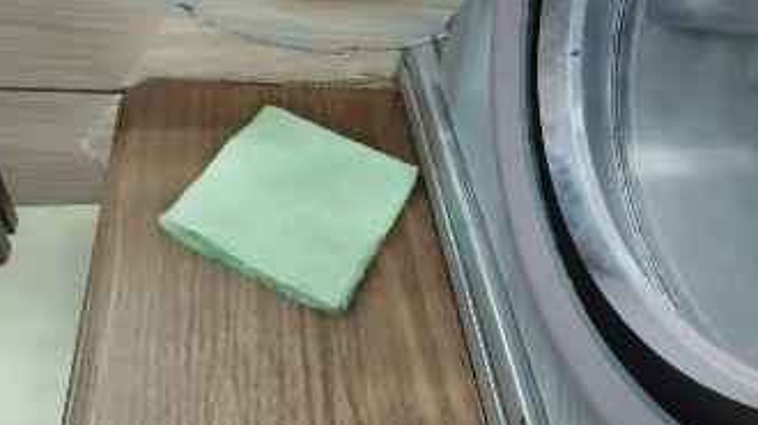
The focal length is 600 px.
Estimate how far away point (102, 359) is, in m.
0.251
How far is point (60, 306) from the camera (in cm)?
38.5
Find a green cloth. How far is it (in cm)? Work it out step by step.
Pixel: (311, 203)
Endpoints: (211, 162), (378, 245)
Apparent span = sqrt((378 - 211)^2 + (245 - 162)^2) = 186 px
Actual span: about 10.2 cm
Distance from the camera = focal length * actual span / apparent span = 600 * 10.2 / 186 = 32.9 cm
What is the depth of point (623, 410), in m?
0.163
